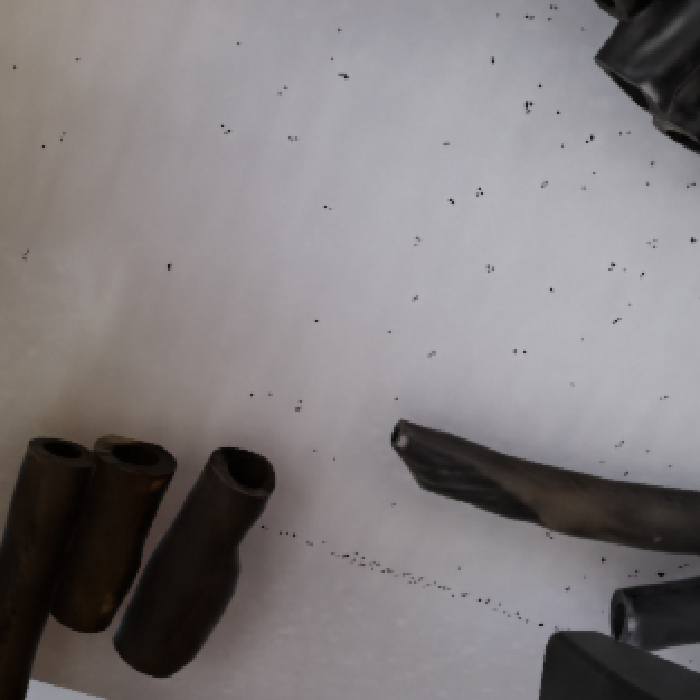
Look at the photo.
distance camera the point at (57,607) 196 mm
What's the distance between the point at (560,224) and the point at (515,155)? 13 mm
Which has the lower depth value, the point at (126,108) or the point at (298,560)? the point at (126,108)
How far back from the lens is the point at (560,224)? 195 mm
Say the depth of the point at (515,155). 190 mm
Camera distance of the point at (171,430)? 197 mm
is the point at (417,19) closer than 80 mm to the camera no
Now find how far the point at (171,430) is from the point at (57,607). 35 mm
